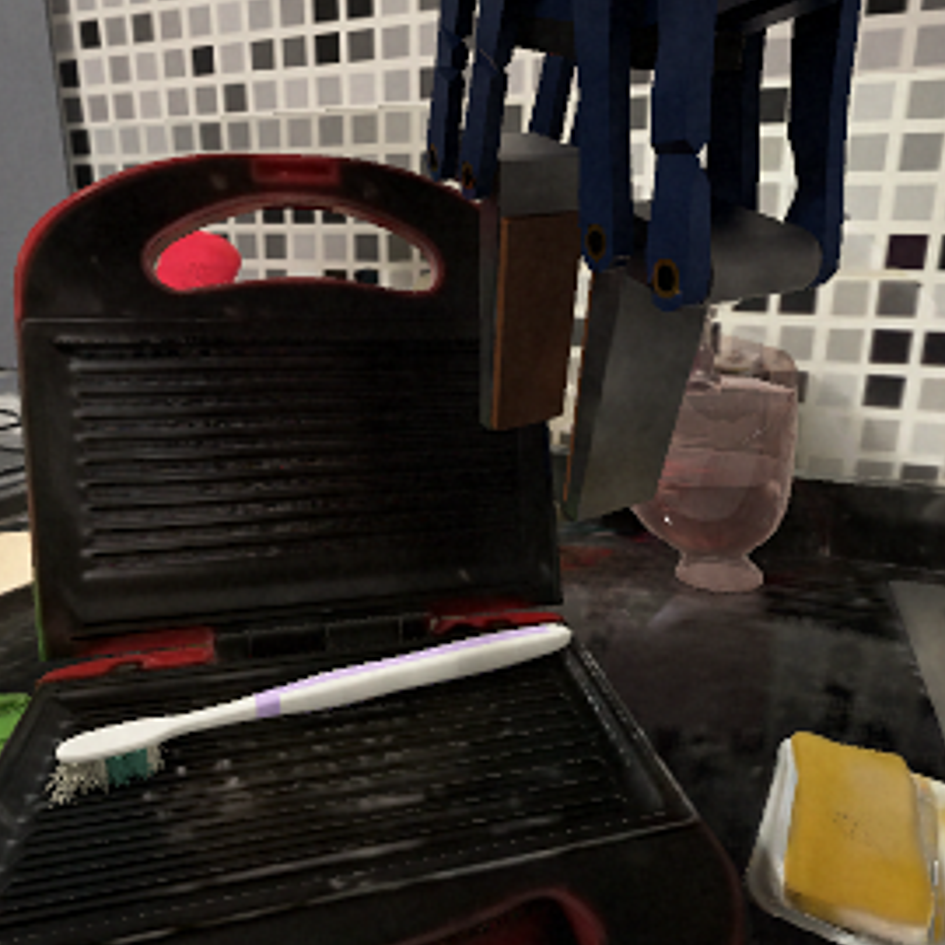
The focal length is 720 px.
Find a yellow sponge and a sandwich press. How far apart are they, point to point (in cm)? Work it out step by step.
Yellow sponge: at (831, 848), depth ~ 24.8 cm
Sandwich press: at (519, 796), depth ~ 23.2 cm
Gap across the image ~ 11.0 cm
Depth gap = 24.8 - 23.2 = 1.6 cm
Total distance = sqrt(gap across the image**2 + depth gap**2) = sqrt(11.0**2 + 1.6**2) = 11.1 cm
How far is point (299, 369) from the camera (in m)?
0.31
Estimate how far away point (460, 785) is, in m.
0.24
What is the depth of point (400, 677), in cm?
27.1
